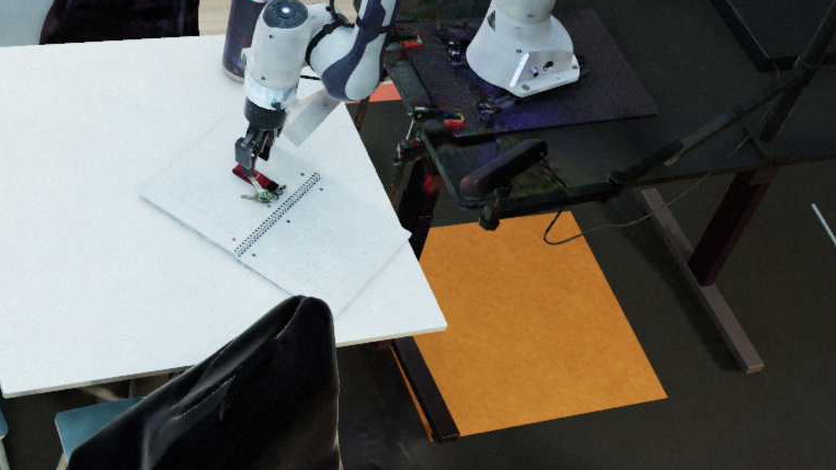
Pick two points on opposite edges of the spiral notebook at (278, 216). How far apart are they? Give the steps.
True span ≈ 40.4 cm
Opposite edges: (184, 155), (372, 277)
Span in pixels = sqrt((372 - 184)^2 + (277 - 155)^2) = 224 px
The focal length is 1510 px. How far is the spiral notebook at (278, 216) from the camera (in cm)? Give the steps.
Depth = focal length * true span / span in pixels = 1510 * 40.4 / 224 = 272.3 cm
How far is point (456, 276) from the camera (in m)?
3.709
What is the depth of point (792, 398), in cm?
378.4
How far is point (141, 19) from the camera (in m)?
2.933
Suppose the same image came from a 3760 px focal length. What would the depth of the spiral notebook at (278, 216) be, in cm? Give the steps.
Depth = focal length * true span / span in pixels = 3760 * 40.4 / 224 = 678.1 cm
